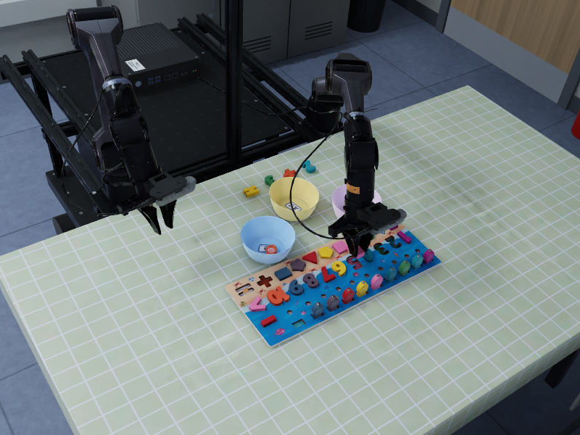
depth to the puzzle board near (393, 251): 1.4 m
nearer to lens (the blue bowl near (283, 231) / the spot at (19, 199)): The blue bowl near (283, 231)
the spot at (45, 228) range from camera: 2.5 m
sensor-to-spot at (135, 46) distance: 2.0 m
the spot at (9, 327) z distance from camera: 2.1 m
which farther the spot at (359, 126) vs the spot at (49, 233): The spot at (49, 233)
the spot at (374, 215) distance to camera: 1.2 m
